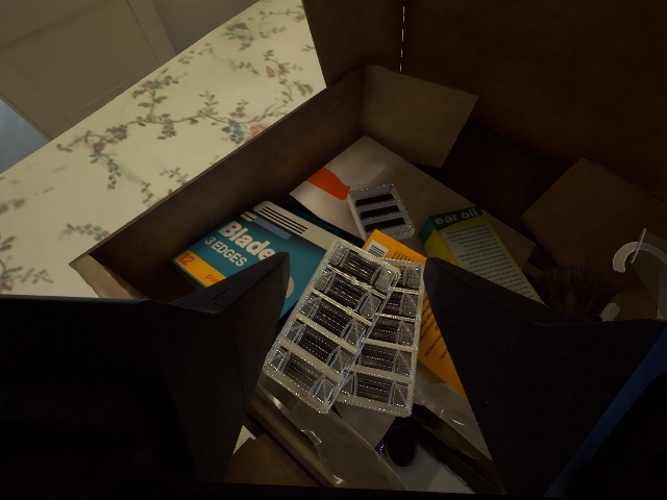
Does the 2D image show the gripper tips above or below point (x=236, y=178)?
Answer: below
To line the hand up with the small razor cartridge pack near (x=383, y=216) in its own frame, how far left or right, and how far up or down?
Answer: right by 28 millimeters, down by 14 millimeters
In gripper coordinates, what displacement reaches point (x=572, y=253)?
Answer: right by 204 millimeters, down by 52 millimeters, forward by 123 millimeters
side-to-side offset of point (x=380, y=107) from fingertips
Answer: right by 30 millimeters
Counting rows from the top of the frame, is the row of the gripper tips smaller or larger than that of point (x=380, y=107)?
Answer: larger
